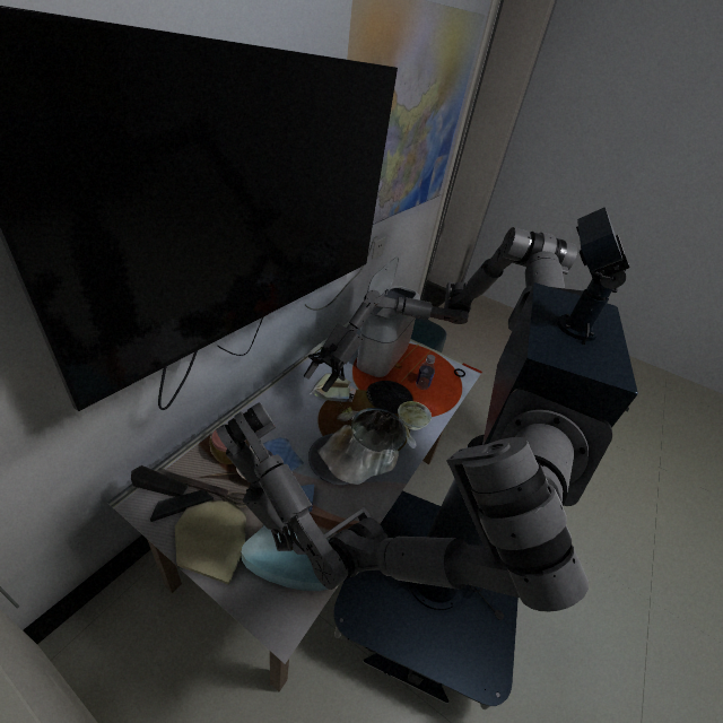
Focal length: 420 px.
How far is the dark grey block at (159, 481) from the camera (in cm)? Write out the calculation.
True size ≈ 15.5 cm
Endpoints: (131, 474), (188, 489)
Size in pixels = √((188 - 131)² + (489 - 474)²) = 59 px
Depth = focal length × true size / size in pixels = 420 × 15.5 / 59 = 110.3 cm
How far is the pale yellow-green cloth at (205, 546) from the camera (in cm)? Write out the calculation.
True size ≈ 18.2 cm
Endpoints: (196, 572), (222, 501)
Size in pixels = √((222 - 196)² + (572 - 501)²) = 76 px
Depth = focal length × true size / size in pixels = 420 × 18.2 / 76 = 100.6 cm
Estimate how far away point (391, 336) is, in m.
1.47
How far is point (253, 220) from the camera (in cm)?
103.0
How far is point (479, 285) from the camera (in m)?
1.19
